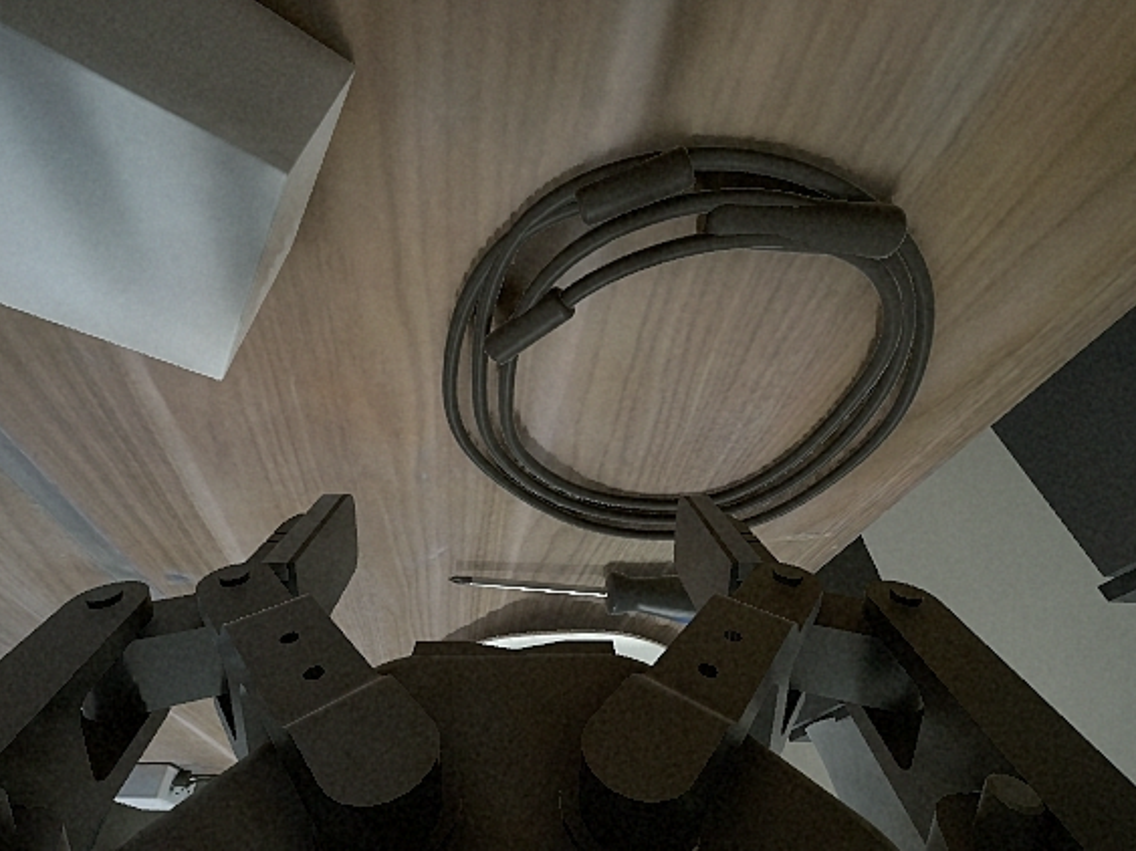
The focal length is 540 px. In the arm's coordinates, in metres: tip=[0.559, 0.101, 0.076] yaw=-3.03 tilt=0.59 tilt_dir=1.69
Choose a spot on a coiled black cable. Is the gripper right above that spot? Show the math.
Coiled black cable: at (618, 184)
Going straight down, the gripper lands at: (519, 353)
Error right in the image ≈ 0.029 m
Error up in the image ≈ 0.058 m
Image right, in the arm's axes = (cos(yaw), sin(yaw)) = (cos(-3.03), sin(-3.03)) = (-0.994, -0.111)
Image up, in the arm's axes = (-sin(yaw), cos(yaw)) = (0.111, -0.994)
Move = error right × image right + error up × image up = 0.029 × (-0.994, -0.111) + 0.058 × (0.111, -0.994) = (-0.022, -0.061) m
Goal = tip + move = (0.559, 0.101) + (-0.022, -0.061) = (0.537, 0.040) m
Distance to move = √((-0.022)² + (-0.061)²) = 0.065 m
Lined up (within 0.02 m)? 0.065 ≥ 0.02, so no
